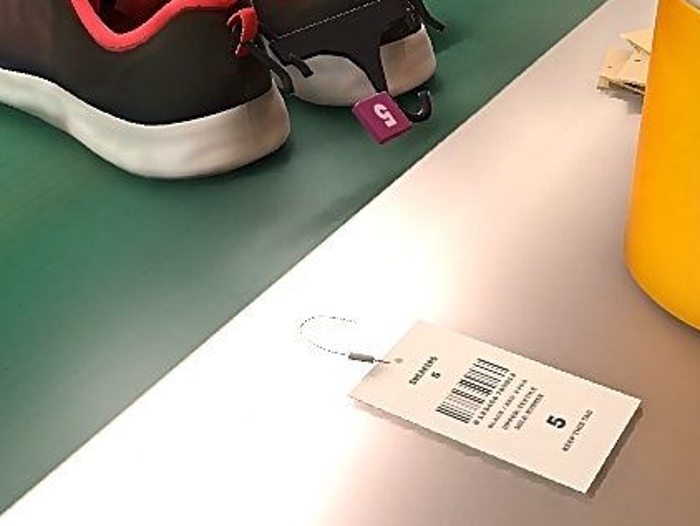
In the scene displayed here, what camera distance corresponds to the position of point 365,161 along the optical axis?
523 mm

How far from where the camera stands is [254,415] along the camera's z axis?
1.153ft

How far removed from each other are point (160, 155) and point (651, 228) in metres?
0.222

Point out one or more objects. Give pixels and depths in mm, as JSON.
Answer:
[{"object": "white tag", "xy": [442, 367], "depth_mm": 366}]

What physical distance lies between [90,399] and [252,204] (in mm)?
134

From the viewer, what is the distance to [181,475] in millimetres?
331

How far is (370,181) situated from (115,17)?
20.3 cm

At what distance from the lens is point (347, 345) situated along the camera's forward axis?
37.9cm

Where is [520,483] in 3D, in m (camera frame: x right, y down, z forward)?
(0.049, 0.063, 0.326)

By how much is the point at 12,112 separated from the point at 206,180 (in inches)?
4.92

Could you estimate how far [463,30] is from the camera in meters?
0.652

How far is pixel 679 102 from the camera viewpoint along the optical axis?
357 millimetres

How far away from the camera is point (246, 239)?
0.470m

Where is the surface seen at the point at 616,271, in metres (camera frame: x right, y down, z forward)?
(0.099, 0.003, 0.414)

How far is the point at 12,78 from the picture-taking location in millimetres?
552
